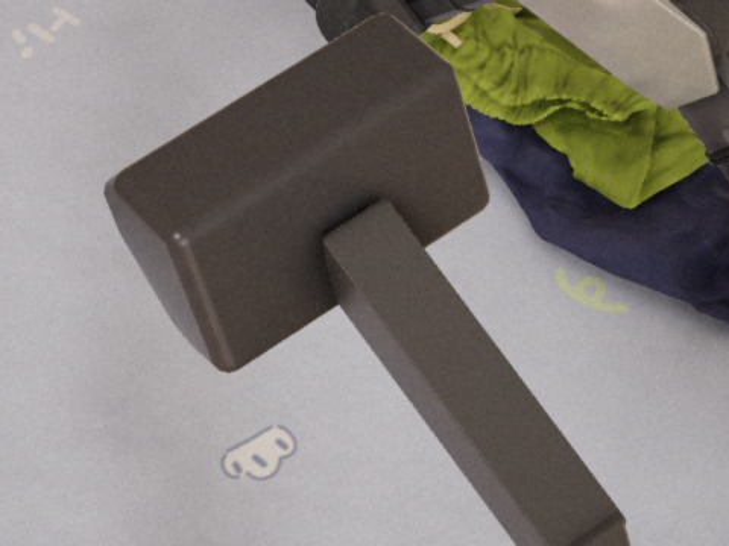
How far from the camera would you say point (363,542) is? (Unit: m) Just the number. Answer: 1.64
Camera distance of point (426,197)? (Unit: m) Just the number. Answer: 1.14
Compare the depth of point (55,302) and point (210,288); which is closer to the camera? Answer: point (210,288)
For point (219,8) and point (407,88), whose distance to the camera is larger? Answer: point (219,8)
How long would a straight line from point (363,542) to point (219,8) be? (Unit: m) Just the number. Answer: 0.47
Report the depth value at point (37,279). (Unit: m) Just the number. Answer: 1.77
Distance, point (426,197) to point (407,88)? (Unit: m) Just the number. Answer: 0.06
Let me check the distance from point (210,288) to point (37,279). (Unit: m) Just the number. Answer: 0.69
